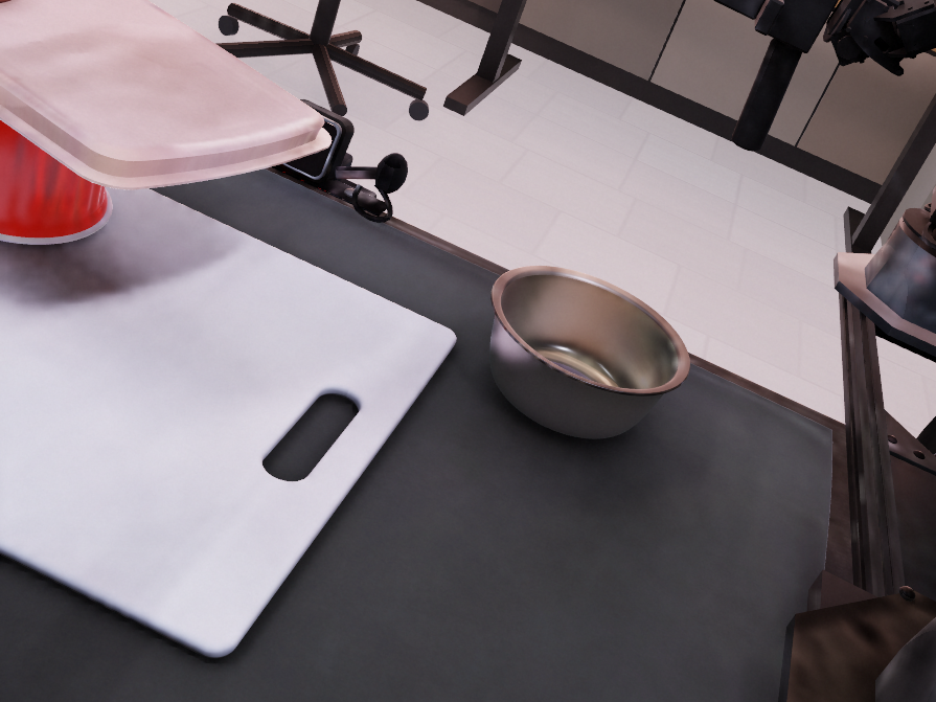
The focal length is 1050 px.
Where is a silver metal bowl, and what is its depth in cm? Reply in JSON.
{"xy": [561, 365], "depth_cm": 65.1}
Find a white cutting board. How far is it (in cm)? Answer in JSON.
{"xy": [106, 339], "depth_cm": 51.1}
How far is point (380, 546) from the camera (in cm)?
47.3
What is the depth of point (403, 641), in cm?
43.3
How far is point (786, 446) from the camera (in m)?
0.673
